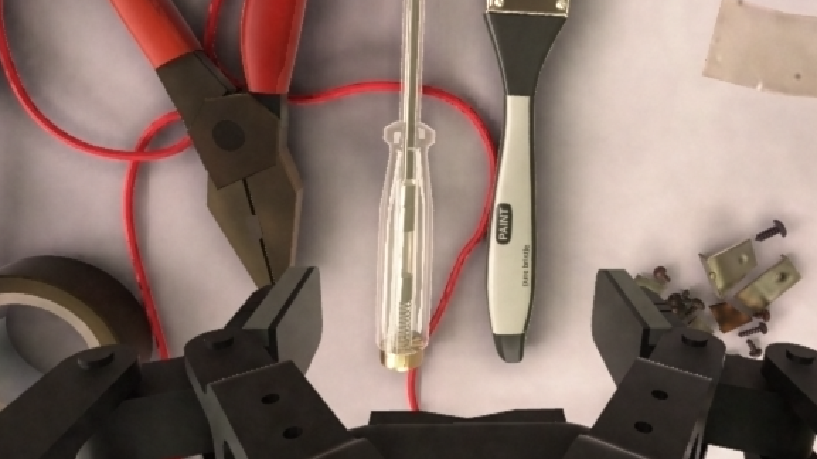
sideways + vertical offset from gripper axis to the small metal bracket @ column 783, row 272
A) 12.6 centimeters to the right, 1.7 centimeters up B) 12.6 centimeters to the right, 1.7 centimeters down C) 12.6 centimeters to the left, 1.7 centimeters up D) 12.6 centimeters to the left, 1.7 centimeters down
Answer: B
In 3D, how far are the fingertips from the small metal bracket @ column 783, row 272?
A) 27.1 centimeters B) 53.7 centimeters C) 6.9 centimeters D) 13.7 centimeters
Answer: D
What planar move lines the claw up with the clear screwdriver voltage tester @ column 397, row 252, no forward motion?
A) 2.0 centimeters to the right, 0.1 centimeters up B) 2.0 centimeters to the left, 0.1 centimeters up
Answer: B
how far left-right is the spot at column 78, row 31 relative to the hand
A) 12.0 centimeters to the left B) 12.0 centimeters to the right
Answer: A
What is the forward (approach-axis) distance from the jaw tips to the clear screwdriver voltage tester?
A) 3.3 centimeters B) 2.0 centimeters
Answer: A
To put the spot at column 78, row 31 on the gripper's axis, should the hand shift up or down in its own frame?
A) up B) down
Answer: A
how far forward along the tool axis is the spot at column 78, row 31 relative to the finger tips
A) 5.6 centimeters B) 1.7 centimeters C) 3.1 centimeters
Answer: A
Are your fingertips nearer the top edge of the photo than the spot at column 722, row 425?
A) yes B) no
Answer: A
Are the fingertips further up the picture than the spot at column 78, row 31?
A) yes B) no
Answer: B
